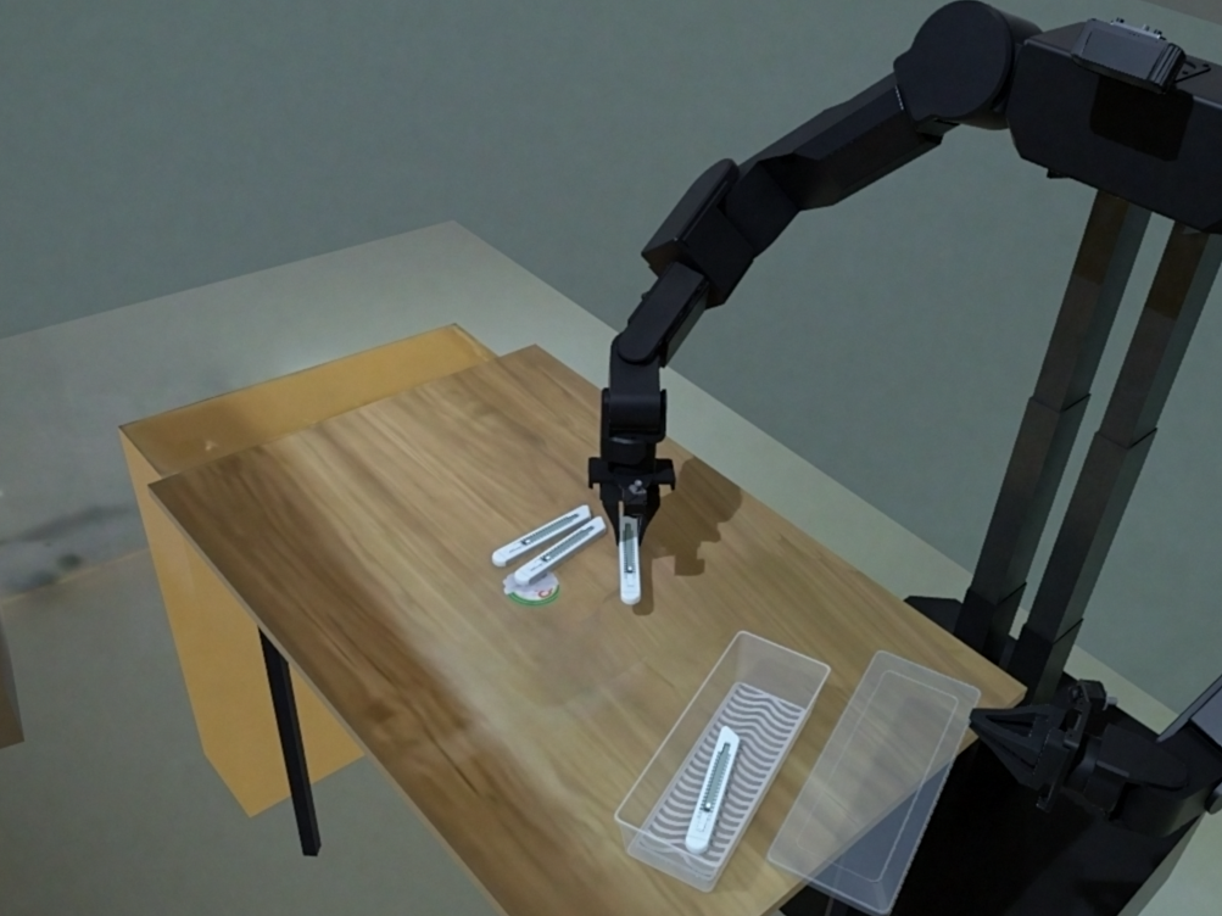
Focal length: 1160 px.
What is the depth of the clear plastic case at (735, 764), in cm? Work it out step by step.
True size ≈ 11.4 cm
Endpoints: (672, 729), (771, 784)
Size in the image = sqrt((771 - 672)^2 + (784 - 729)^2) = 113 px
Distance from the camera = focal length * true size / size in the image = 1160 * 11.4 / 113 = 117.0 cm
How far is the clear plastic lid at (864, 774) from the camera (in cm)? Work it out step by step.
True size ≈ 11.3 cm
Endpoints: (820, 754), (934, 806)
Size in the image = sqrt((934 - 820)^2 + (806 - 754)^2) = 125 px
Distance from the camera = focal length * true size / size in the image = 1160 * 11.3 / 125 = 104.9 cm
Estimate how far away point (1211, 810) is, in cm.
109.0
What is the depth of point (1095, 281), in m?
1.326
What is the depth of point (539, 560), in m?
1.403
